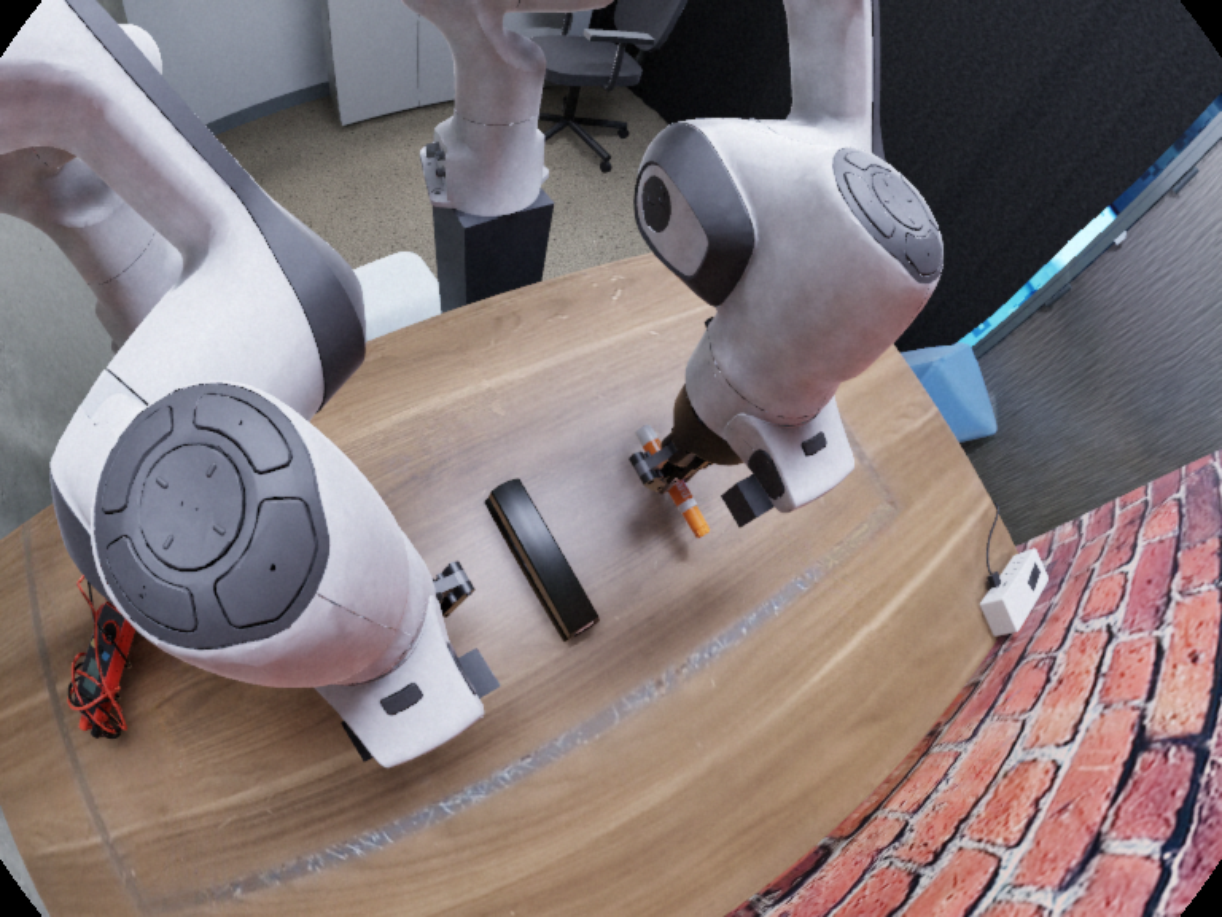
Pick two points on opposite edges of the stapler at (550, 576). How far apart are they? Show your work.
Actual size ~ 14.6 cm
Endpoints: (498, 485), (582, 631)
Size in pixels = sqrt((582 - 498)**2 + (631 - 485)**2) = 168 px
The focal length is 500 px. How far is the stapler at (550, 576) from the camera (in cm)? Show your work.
Distance = focal length * actual size / size in pixels = 500 * 14.6 / 168 = 43.5 cm
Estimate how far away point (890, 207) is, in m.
0.171
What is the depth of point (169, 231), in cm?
13.7
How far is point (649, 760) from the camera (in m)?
0.409
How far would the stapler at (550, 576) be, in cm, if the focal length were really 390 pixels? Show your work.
Distance = focal length * actual size / size in pixels = 390 * 14.6 / 168 = 33.9 cm
